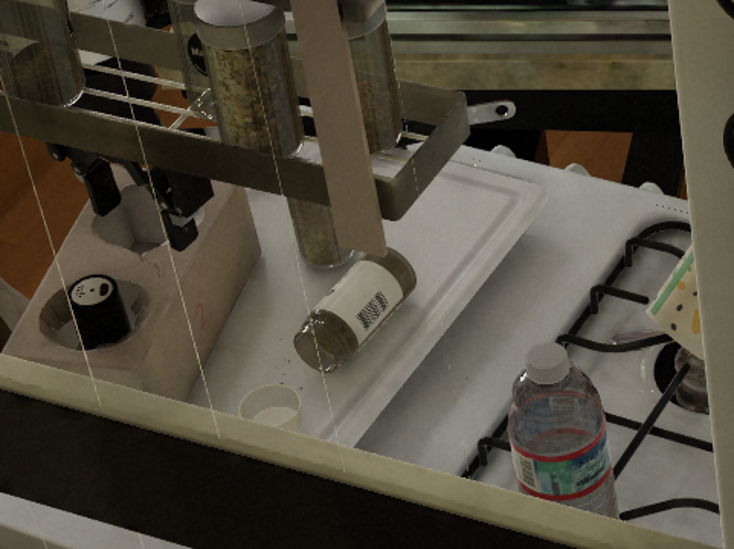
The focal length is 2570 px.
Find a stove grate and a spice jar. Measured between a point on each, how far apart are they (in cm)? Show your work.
Stove grate: pixel (627, 261), depth: about 198.1 cm
Spice jar: pixel (232, 92), depth: about 129.8 cm
Difference in the image plane: about 23.3 cm
Depth difference = 198.1 - 129.8 = 68.3 cm
Distance = sqrt(difference in the image plane^2 + depth difference^2) = sqrt(23.3^2 + 68.3^2) = 72.2 cm
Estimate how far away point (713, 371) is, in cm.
135.8
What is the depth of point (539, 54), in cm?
233.1
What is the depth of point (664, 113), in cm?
235.1
